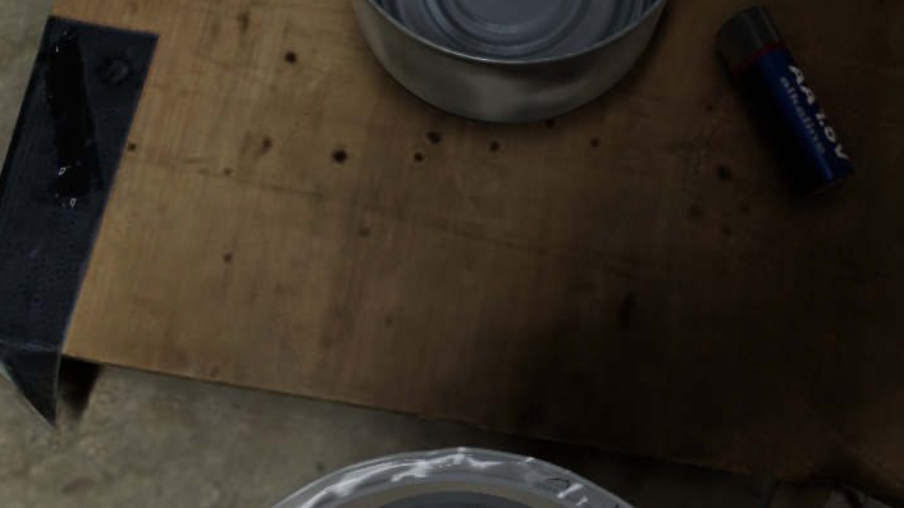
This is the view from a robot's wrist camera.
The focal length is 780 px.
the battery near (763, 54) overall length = 50 mm
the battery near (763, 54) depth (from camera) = 194 mm
